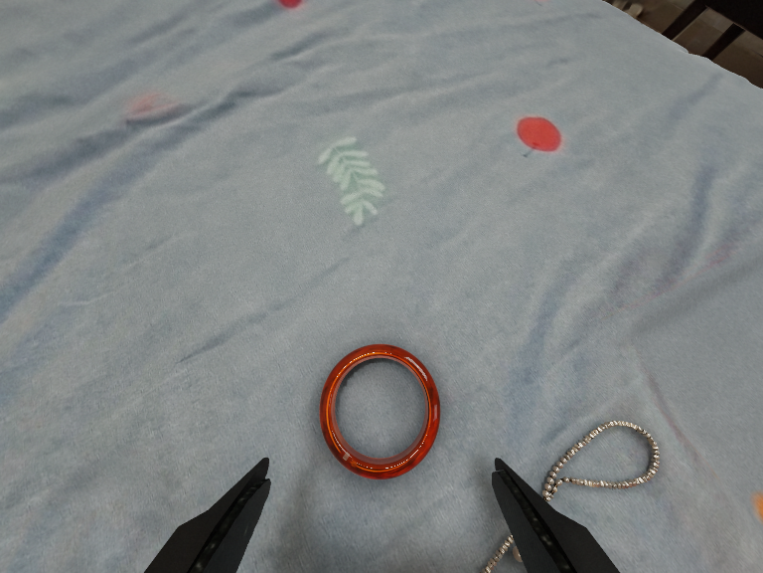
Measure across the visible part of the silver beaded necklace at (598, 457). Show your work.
Real size ≈ 6.8 cm
Opposite edges: (554, 465), (658, 448)
Size in pixels = √((658 - 554)² + (465 - 448)²) = 105 px
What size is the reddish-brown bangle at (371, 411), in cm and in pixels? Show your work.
Real size ≈ 7.5 cm
Opposite edges: (319, 411), (440, 411)
Size in pixels = 440 - 319 = 121 px
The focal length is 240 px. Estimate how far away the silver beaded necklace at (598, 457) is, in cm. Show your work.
Depth = focal length × real size / size in pixels = 240 × 6.8 / 105 = 15.5 cm
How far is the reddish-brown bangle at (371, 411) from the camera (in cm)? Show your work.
Depth = focal length × real size / size in pixels = 240 × 7.5 / 121 = 14.9 cm
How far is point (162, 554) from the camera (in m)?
0.07
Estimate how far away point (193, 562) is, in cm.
6.4
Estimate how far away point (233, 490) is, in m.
0.09
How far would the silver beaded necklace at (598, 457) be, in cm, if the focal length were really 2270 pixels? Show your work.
Depth = focal length × real size / size in pixels = 2270 × 6.8 / 105 = 147.0 cm
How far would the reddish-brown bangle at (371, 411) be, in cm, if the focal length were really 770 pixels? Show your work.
Depth = focal length × real size / size in pixels = 770 × 7.5 / 121 = 47.7 cm
